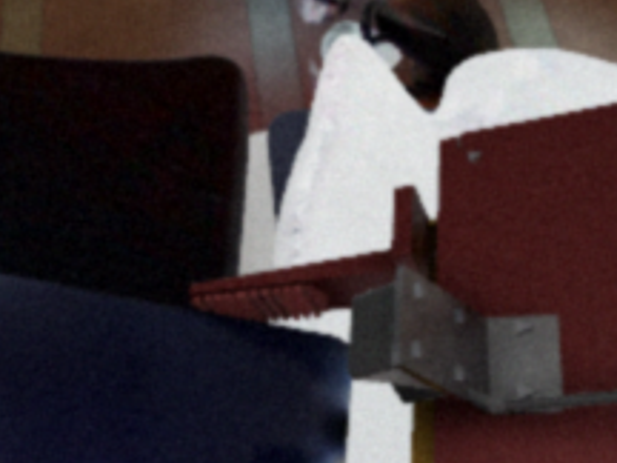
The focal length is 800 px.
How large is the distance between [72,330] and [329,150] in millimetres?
205

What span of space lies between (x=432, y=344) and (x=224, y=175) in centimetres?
22.1

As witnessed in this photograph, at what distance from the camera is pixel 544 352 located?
0.213 metres

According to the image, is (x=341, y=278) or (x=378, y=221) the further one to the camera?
(x=378, y=221)

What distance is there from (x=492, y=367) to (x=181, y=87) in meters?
0.280

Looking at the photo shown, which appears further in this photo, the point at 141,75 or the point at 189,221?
the point at 141,75

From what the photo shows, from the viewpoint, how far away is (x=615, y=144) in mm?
242

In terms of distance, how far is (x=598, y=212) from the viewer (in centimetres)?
23.2

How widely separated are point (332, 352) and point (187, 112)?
0.193m

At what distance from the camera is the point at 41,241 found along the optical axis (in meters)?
0.384

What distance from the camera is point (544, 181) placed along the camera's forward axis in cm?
24.4

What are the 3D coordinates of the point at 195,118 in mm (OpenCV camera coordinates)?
(-60, -60, 426)

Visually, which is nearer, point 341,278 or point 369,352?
point 369,352

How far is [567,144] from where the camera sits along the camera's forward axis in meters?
0.248

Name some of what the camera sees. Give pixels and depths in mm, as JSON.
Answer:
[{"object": "black phone", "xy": [87, 352], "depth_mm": 265}]

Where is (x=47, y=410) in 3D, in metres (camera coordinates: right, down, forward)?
(-0.086, 0.059, 0.252)

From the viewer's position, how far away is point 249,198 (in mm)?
505

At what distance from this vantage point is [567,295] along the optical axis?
0.727 feet
